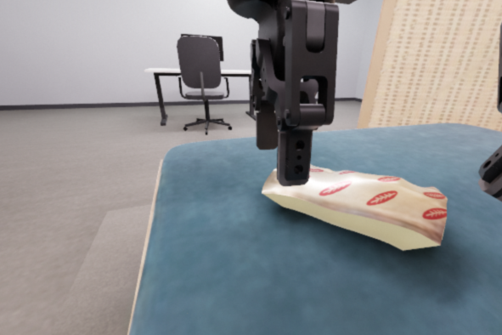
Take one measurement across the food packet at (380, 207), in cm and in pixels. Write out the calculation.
True size: about 14.6 cm
Endpoints: (268, 176), (444, 226)
Size in the image = sqrt((444 - 268)^2 + (226 - 176)^2) = 183 px
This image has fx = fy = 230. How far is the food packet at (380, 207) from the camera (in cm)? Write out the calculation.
Distance = focal length * true size / size in the image = 230 * 14.6 / 183 = 18.3 cm
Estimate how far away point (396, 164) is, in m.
0.331
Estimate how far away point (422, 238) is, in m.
0.156
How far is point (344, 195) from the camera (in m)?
0.193
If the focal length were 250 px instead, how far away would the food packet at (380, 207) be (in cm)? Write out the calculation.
Distance = focal length * true size / size in the image = 250 * 14.6 / 183 = 19.9 cm
